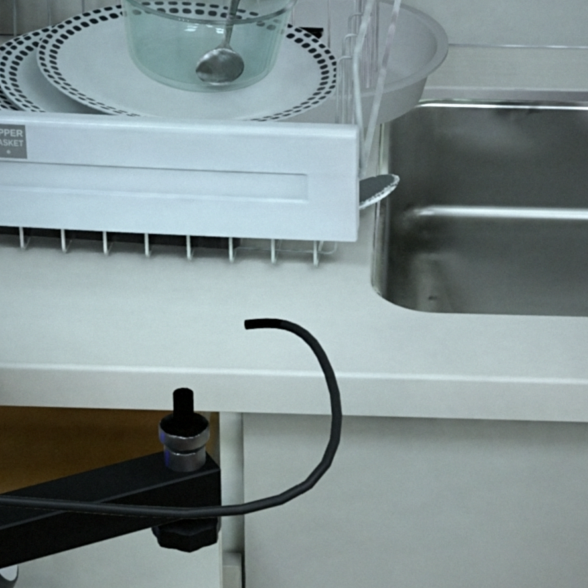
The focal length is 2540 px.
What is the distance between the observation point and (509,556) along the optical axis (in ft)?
6.736

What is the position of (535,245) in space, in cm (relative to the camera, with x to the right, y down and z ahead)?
(22.9, -4.6, 240.5)

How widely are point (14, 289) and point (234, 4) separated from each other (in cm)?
34.7

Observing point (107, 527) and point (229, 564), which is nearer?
point (107, 527)

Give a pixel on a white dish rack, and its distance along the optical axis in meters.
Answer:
[11,188], 2.062 meters

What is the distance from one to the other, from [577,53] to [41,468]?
701mm

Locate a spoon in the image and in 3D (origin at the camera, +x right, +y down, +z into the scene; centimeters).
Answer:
[369, 194], at (6.4, -8.5, 215.7)

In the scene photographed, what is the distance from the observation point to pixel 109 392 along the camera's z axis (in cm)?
196.3

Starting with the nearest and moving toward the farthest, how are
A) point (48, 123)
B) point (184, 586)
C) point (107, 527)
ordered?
point (107, 527) → point (184, 586) → point (48, 123)

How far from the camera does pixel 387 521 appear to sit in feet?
6.699

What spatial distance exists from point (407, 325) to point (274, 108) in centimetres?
25.8

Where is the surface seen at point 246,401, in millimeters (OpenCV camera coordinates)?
(-37, 83, 1961)

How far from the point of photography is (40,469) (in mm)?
2126

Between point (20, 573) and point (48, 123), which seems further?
point (48, 123)

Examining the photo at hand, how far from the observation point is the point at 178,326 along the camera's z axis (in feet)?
6.581

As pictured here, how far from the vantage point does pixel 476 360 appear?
1961mm

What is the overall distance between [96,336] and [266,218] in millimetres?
172

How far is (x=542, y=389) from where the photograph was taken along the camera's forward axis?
76.40 inches

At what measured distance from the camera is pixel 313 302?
6.688ft
